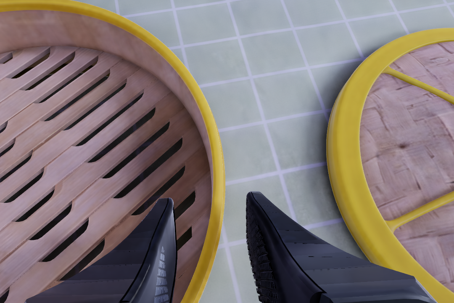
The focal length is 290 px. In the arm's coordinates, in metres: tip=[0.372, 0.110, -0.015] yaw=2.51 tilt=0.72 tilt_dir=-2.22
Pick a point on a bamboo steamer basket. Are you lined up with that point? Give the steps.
Bamboo steamer basket: pixel (36, 30)
Where the gripper would land if lowered straight down: (205, 223)
Error right in the image ~ -0.102 m
Error up in the image ~ 0.124 m
Image right, in the arm's axes = (cos(yaw), sin(yaw)) = (cos(2.51), sin(2.51)) = (-0.807, 0.590)
Image up, in the arm's axes = (-sin(yaw), cos(yaw)) = (-0.590, -0.807)
Move = error right * image right + error up * image up = -0.102 * (-0.807, 0.590) + 0.124 * (-0.590, -0.807) = (0.009, -0.160) m
Goal = tip + move = (0.372, 0.110) + (0.009, -0.160) = (0.381, -0.050) m
Length of the move = sqrt(0.009**2 + (-0.160)**2) = 0.160 m
Lined up (within 0.02 m)? 0.160 >= 0.02, so no
